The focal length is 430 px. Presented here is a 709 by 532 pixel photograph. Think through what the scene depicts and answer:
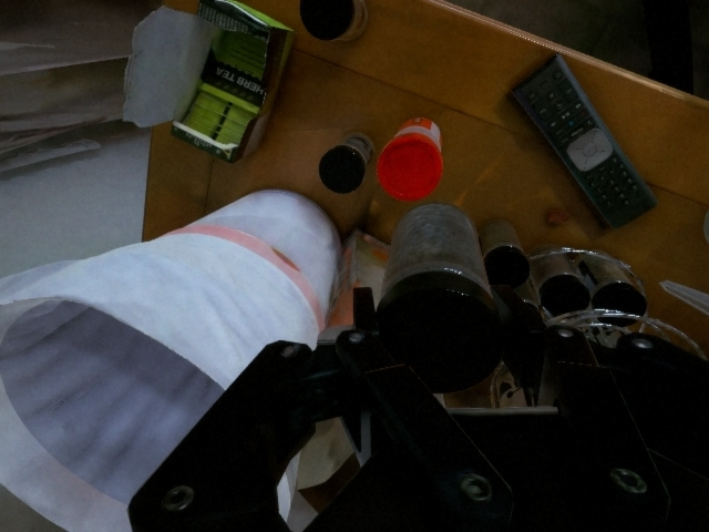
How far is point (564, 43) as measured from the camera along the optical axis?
115.2 centimetres

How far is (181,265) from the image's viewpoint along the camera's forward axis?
0.257 metres

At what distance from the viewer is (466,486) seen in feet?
0.223

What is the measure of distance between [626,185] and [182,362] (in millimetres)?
493

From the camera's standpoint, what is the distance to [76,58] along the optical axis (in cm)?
84.8

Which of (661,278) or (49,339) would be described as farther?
(661,278)

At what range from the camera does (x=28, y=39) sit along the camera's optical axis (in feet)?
2.500

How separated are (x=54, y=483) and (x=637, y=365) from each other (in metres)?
0.404

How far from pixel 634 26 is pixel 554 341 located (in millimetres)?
1357

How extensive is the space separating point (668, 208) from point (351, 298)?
1.161 feet

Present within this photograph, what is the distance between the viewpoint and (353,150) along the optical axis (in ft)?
1.327

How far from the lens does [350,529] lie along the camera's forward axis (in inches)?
2.69

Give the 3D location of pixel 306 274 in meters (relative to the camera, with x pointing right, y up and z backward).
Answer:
(-0.044, -0.008, -0.389)

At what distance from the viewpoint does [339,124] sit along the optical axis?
47.9 centimetres

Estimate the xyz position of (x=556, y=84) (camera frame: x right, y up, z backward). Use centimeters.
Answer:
(19.0, 17.0, -40.3)

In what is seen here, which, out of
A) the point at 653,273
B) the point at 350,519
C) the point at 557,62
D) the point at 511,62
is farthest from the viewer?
the point at 653,273

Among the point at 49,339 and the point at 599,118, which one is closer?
the point at 49,339
